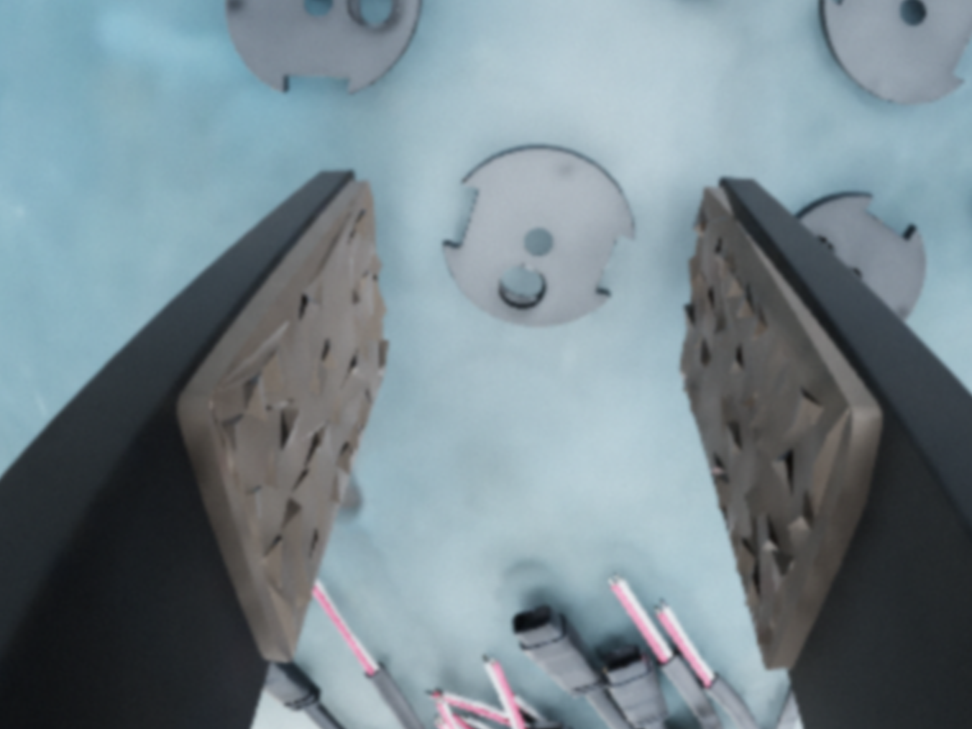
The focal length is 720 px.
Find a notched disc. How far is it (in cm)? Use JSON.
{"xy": [576, 195], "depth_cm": 8.7}
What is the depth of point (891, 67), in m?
0.078
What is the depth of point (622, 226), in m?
0.089
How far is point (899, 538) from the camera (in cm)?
3.6
